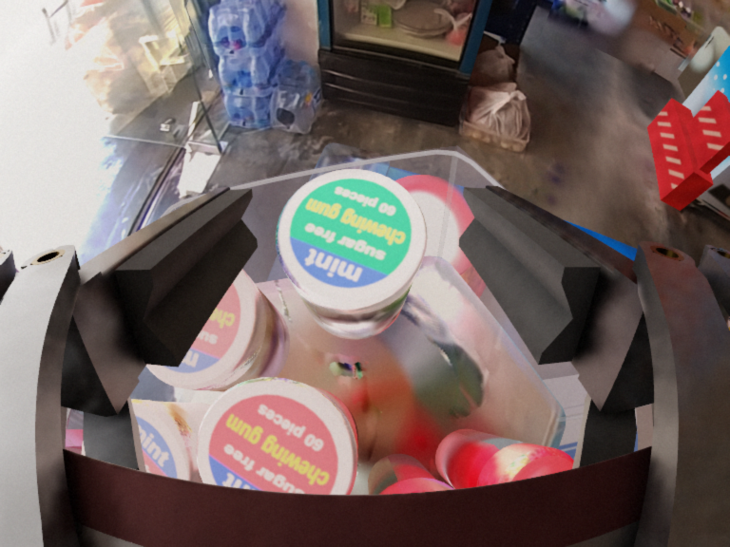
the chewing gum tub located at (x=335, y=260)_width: 4.7cm
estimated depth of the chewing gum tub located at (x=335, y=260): 11.5cm
